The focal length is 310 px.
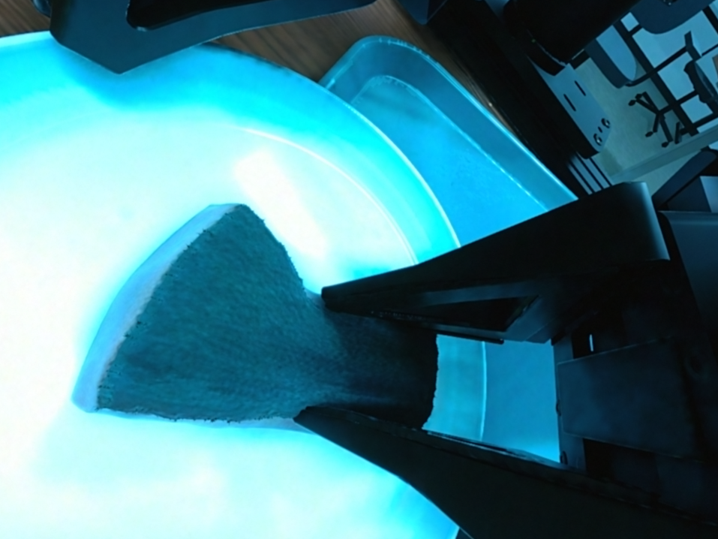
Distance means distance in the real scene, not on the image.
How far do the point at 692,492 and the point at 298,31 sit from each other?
0.235m

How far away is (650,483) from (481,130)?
21.4 cm

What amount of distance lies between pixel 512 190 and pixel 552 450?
16.8 centimetres

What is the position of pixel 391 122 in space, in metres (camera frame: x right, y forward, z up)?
(0.019, 0.190, 0.089)

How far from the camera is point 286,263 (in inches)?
3.23

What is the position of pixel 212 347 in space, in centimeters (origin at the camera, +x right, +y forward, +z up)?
(-3.1, 6.6, -1.6)

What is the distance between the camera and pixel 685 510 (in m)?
0.051

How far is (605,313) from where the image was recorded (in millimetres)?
77

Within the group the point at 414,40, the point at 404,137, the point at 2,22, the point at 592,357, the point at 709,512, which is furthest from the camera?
the point at 414,40

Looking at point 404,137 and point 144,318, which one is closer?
point 144,318

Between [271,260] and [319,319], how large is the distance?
0.021 metres

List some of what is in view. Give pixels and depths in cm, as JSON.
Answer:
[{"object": "dark green sponge", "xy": [222, 279], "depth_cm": 6.8}]

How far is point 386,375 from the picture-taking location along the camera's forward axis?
94 millimetres

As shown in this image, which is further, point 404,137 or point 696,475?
point 404,137

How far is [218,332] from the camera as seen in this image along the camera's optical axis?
0.219 feet

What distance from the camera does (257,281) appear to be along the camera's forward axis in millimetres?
74

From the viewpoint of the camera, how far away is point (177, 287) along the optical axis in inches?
2.47

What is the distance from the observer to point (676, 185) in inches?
2.85
